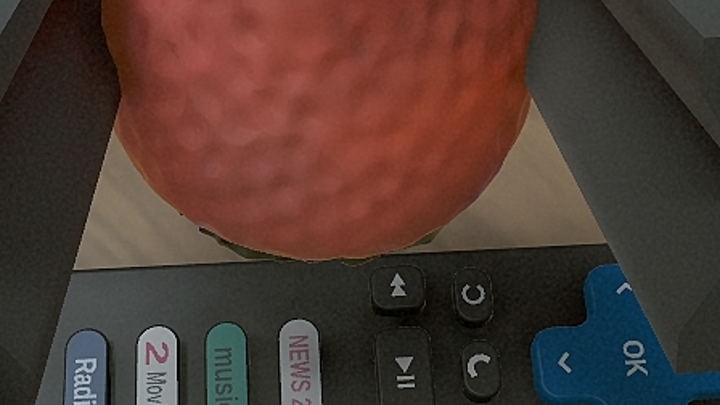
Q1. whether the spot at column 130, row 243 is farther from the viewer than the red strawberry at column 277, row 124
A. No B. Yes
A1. B.

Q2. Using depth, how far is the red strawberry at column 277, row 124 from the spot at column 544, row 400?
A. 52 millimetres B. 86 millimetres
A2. B.

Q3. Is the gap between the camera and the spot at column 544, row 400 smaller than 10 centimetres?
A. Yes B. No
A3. B.

